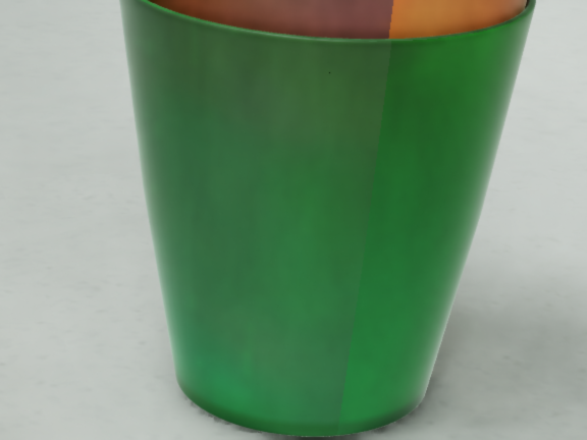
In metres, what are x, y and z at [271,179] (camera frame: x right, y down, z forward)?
(-0.004, -0.007, 0.325)

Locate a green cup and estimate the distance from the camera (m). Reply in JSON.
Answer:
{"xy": [368, 222], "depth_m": 0.330}

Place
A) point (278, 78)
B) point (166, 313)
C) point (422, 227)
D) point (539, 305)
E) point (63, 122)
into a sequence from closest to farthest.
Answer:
point (278, 78) → point (422, 227) → point (166, 313) → point (539, 305) → point (63, 122)

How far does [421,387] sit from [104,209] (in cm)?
12.3

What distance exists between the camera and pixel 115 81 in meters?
0.55

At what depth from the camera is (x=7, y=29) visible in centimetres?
59.8

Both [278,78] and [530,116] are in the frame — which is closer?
[278,78]

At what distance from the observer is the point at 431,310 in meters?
0.35

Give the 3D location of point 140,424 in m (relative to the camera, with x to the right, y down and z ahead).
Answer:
(-0.029, 0.039, 0.357)

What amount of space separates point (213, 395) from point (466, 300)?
0.08 m

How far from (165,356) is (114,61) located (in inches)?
8.06

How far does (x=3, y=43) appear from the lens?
22.96 inches

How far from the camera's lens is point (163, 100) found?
0.33 m

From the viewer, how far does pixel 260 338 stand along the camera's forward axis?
344 millimetres

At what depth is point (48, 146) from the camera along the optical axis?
1.635 ft

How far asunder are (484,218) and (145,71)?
0.507 ft

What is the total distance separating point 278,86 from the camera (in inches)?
12.45

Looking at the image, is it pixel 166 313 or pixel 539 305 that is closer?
pixel 166 313
